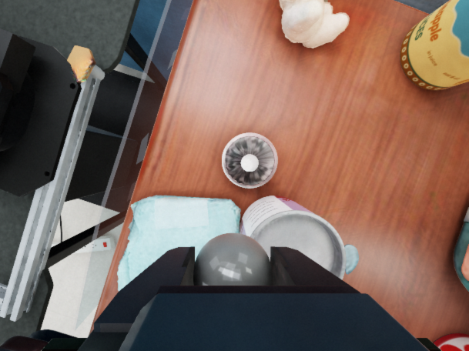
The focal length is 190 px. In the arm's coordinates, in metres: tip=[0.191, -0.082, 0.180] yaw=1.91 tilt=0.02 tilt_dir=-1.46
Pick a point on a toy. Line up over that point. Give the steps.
Toy: pixel (303, 6)
Going straight down, the gripper lands at: (229, 217)
Gap right in the image ≈ 0.051 m
Gap up in the image ≈ 0.158 m
Image right, in the arm's axes = (cos(yaw), sin(yaw)) = (cos(1.91), sin(1.91)) = (-0.333, 0.943)
Image up, in the arm's axes = (-sin(yaw), cos(yaw)) = (-0.943, -0.333)
Move = gap right * image right + gap up * image up = 0.051 * (-0.333, 0.943) + 0.158 * (-0.943, -0.333) = (-0.166, -0.005) m
Target = tip + move = (0.191, -0.082) + (-0.166, -0.005) = (0.025, -0.087) m
Length of the move = sqrt((-0.166)^2 + (-0.005)^2) = 0.166 m
Lined up before the move (within 0.02 m)? 0.166 >= 0.02, so no
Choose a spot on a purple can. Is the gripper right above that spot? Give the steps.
Purple can: pixel (250, 222)
Going straight down, the gripper lands at: (229, 217)
Gap right in the image ≈ 0.015 m
Gap up in the image ≈ 0.004 m
Image right, in the arm's axes = (cos(yaw), sin(yaw)) = (cos(1.91), sin(1.91)) = (-0.333, 0.943)
Image up, in the arm's axes = (-sin(yaw), cos(yaw)) = (-0.943, -0.333)
Move = gap right * image right + gap up * image up = 0.015 * (-0.333, 0.943) + 0.004 * (-0.943, -0.333) = (-0.009, 0.013) m
Target = tip + move = (0.191, -0.082) + (-0.009, 0.013) = (0.182, -0.069) m
Length of the move = sqrt((-0.009)^2 + 0.013^2) = 0.016 m
Lined up (within 0.02 m)? 0.016 < 0.02, so yes
